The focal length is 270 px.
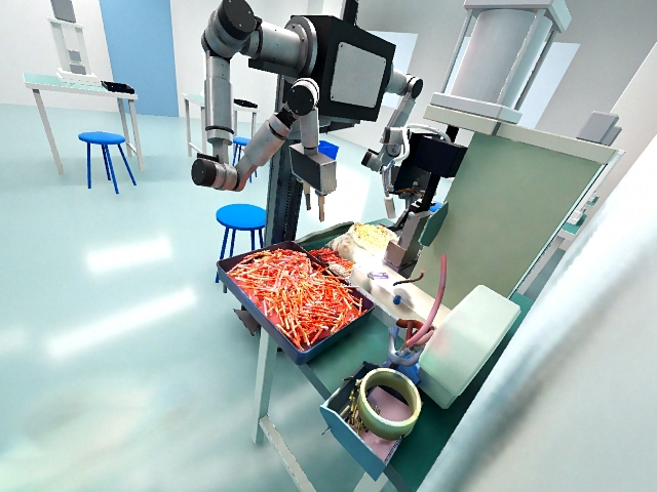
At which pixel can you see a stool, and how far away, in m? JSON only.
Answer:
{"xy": [240, 221], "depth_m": 1.493}

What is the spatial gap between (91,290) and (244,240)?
0.977 metres

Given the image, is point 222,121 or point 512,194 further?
point 222,121

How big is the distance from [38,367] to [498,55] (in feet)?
5.818

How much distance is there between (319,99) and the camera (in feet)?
2.536

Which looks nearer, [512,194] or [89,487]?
[512,194]

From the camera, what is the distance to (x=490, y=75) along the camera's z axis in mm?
443

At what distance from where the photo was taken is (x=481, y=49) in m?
0.441

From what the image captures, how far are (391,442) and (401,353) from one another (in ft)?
0.411

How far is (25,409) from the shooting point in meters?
0.970

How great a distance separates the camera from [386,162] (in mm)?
1076

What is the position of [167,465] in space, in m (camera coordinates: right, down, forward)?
(-0.543, 0.744, 0.916)

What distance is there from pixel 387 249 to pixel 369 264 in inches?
2.41

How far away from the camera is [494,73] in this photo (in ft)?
1.444

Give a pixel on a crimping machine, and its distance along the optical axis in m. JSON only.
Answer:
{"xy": [526, 204], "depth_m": 0.461}

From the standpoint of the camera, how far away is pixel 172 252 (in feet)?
6.132

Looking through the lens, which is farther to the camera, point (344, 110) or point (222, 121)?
point (344, 110)

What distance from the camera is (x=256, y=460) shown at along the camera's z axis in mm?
976

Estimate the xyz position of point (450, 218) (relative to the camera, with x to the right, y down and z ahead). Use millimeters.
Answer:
(251, -56, 560)
